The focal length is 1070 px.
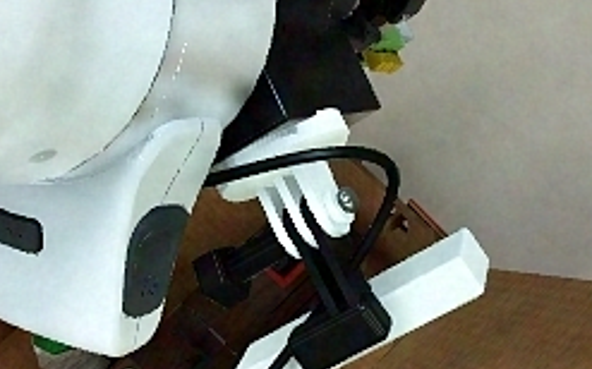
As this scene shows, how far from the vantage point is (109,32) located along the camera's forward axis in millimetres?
207

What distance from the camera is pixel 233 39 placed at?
0.246 m

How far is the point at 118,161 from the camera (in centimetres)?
24.1

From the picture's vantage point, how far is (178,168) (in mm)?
255

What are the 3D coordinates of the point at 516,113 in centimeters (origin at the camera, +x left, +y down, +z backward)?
(-12.7, -4.1, -61.1)

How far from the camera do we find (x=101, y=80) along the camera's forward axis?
0.696 ft

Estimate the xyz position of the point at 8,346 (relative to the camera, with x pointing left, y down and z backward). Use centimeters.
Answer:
(15.2, 8.6, -57.6)

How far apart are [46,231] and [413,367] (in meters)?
0.210

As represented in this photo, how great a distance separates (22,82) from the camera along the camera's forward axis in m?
0.184

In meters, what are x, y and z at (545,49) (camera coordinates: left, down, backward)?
(-0.147, -0.080, -0.625)

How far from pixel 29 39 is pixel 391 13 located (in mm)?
218

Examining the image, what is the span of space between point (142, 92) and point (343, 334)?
0.094 meters

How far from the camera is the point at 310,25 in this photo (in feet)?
0.988

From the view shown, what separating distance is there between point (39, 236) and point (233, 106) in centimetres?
5.6

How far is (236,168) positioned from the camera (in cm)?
26.9

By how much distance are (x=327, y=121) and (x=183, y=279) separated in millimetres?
315

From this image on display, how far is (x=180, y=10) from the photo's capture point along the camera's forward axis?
0.730 ft
